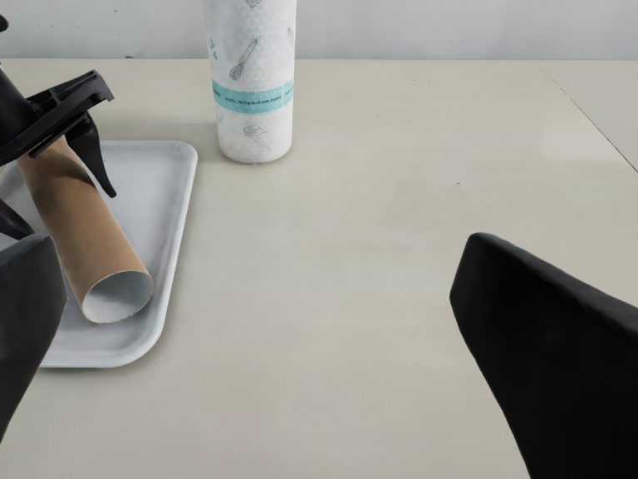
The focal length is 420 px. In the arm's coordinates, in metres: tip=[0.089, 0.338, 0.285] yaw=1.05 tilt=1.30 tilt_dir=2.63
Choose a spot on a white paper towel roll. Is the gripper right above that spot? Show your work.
White paper towel roll: at (266, 31)
Where the gripper would land: (266, 471)
Gap right in the image ≈ 0.005 m
Gap up in the image ≈ 0.296 m
Image right, in the arm's axes = (cos(yaw), sin(yaw)) = (cos(1.05), sin(1.05)) = (0.498, 0.867)
Image up, in the arm's axes = (-sin(yaw), cos(yaw)) = (-0.867, 0.498)
Move = gap right × image right + gap up × image up = 0.005 × (0.498, 0.867) + 0.296 × (-0.867, 0.498) = (-0.254, 0.152) m
New position = tip + move = (0.089, 0.338) + (-0.254, 0.152) = (-0.165, 0.490) m
Distance to move = √((-0.254)² + 0.152²) = 0.296 m
Lined up (within 0.02 m)? 0.296 ≥ 0.02, so no
